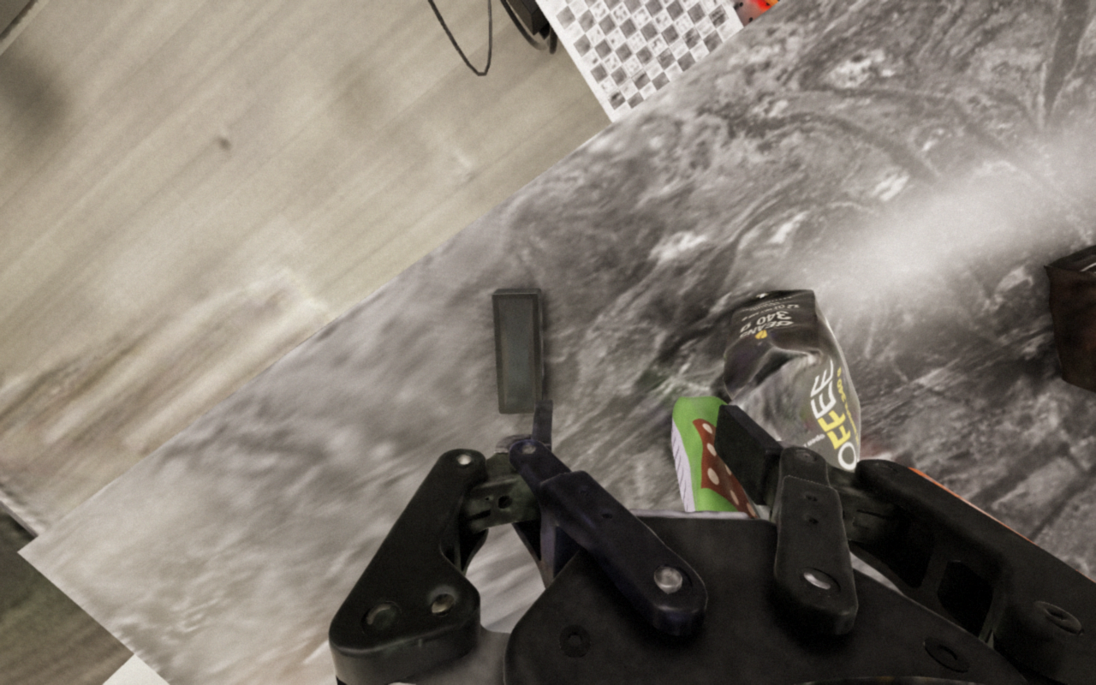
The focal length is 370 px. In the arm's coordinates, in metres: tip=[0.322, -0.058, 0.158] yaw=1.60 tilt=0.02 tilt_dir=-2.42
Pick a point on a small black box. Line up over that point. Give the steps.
Small black box: at (527, 332)
Going straight down, the gripper lands at: (594, 321)
Gap right in the image ~ -0.064 m
Gap up in the image ~ -0.006 m
Image right, in the arm's axes = (cos(yaw), sin(yaw)) = (cos(1.60), sin(1.60)) = (-0.029, 1.000)
Image up, in the arm's axes = (-sin(yaw), cos(yaw)) = (-1.000, -0.029)
Move = gap right * image right + gap up * image up = -0.064 * (-0.029, 1.000) + (-0.006) * (-1.000, -0.029) = (0.008, -0.064) m
Target = tip + move = (0.322, -0.058) + (0.008, -0.064) = (0.330, -0.122) m
Length of the move = sqrt(0.008**2 + (-0.064)**2) = 0.064 m
Already lined up (within 0.02 m)? 0.064 >= 0.02, so no
